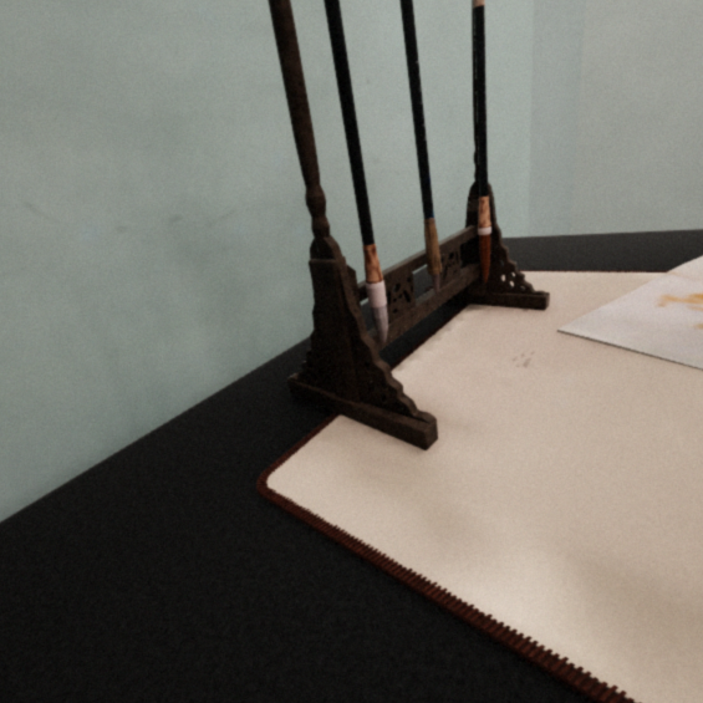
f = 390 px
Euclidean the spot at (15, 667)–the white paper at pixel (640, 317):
50.7 centimetres
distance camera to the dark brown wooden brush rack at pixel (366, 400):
28.9 centimetres
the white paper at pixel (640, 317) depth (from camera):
37.7 centimetres
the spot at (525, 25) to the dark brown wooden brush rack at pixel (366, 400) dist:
112.4 centimetres
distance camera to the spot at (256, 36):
39.9 centimetres
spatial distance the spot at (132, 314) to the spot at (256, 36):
31.8 centimetres
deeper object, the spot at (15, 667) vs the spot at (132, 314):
the spot at (132, 314)
